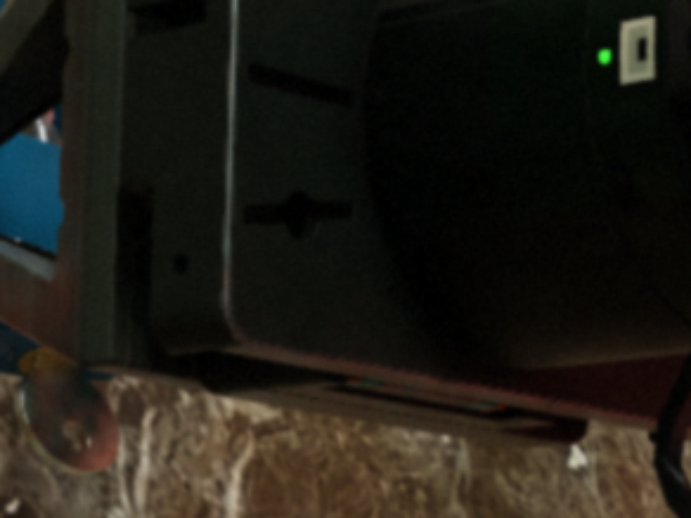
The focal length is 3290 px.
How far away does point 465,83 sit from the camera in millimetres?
385

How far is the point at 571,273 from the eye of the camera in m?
0.383

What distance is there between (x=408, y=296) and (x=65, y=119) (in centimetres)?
5.1

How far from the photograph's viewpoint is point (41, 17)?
0.425 meters

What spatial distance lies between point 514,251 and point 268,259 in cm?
2.9

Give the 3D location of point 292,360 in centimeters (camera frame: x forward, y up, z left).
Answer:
(38.7, -1.2, 0.6)

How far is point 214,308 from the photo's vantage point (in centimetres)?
37.6

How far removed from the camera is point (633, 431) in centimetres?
74.8

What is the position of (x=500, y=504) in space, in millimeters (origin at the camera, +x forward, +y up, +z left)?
(692, -52, -32)

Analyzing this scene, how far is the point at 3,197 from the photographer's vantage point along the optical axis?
1.546ft

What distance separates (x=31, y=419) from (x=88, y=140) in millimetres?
67

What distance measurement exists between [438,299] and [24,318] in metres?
0.057

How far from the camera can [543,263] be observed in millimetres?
384

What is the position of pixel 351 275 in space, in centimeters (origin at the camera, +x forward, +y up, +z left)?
(39.1, -0.2, -0.1)

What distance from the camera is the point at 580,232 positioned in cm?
37.8

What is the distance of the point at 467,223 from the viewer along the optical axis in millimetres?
387
